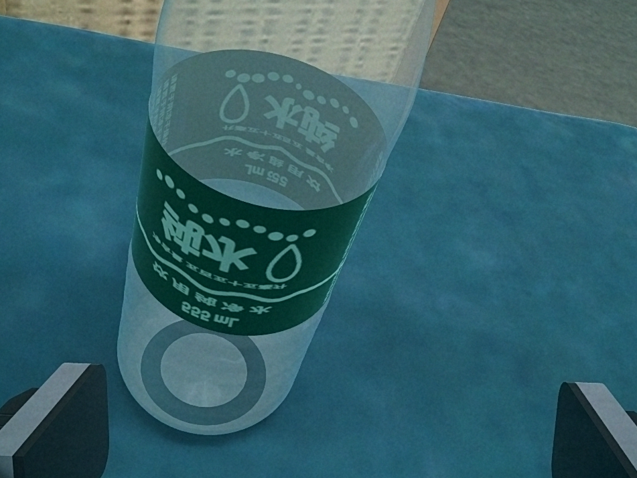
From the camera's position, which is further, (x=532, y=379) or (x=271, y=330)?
(x=532, y=379)

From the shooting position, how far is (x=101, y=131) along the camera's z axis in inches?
13.89

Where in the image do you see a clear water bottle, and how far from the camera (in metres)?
(267,234), 0.184 metres

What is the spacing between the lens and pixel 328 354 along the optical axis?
0.30 m

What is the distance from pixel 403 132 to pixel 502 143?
0.06 meters

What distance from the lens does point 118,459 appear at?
251 mm

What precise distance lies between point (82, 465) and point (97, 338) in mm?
150

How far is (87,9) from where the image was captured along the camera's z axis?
2.222 feet

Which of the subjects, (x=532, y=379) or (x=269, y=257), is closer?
(x=269, y=257)

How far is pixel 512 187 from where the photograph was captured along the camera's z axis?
1.326ft

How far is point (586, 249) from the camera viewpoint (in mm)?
385

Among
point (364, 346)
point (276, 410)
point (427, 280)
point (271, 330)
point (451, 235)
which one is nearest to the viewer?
point (271, 330)

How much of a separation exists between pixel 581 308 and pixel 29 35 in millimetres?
301

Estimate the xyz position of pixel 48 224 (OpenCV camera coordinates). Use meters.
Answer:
(-0.108, -0.006, 0.308)

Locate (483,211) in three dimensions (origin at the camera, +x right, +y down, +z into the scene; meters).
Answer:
(0.083, -0.014, 0.385)

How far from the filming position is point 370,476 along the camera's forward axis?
269 mm

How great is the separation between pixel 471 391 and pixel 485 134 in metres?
0.18

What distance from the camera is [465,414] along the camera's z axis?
29.8cm
